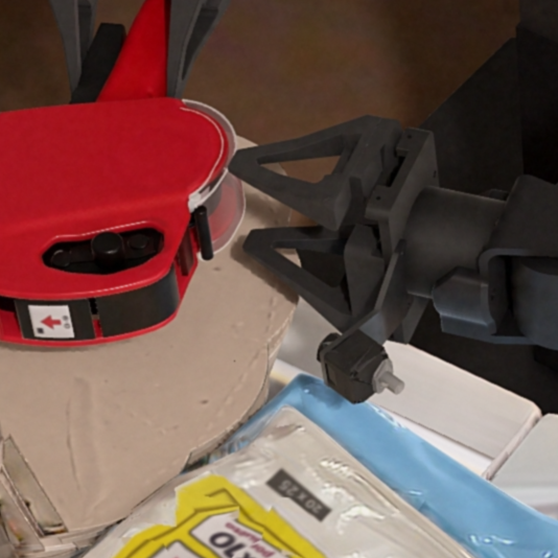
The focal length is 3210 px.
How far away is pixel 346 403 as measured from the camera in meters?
1.708

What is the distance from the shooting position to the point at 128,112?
170.9 cm

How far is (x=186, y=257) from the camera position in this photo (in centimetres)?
166.9

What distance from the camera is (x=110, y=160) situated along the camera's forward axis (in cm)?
168.6

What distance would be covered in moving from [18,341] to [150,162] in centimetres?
11.7

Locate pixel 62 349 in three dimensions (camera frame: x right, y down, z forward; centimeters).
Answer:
(-11.8, 3.8, 174.6)

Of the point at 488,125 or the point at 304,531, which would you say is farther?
the point at 488,125

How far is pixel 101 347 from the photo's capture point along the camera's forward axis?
174.4 centimetres

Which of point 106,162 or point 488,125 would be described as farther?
point 488,125

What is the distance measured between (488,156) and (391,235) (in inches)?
39.76

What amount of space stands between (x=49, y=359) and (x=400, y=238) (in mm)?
226

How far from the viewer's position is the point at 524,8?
7.191 ft

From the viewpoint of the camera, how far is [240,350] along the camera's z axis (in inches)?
68.24

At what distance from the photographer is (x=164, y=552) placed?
1.636 m

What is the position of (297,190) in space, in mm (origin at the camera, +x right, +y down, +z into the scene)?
(9, -45, 1632)

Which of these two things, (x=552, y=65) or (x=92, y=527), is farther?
(x=552, y=65)

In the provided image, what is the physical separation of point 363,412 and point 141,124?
0.193m
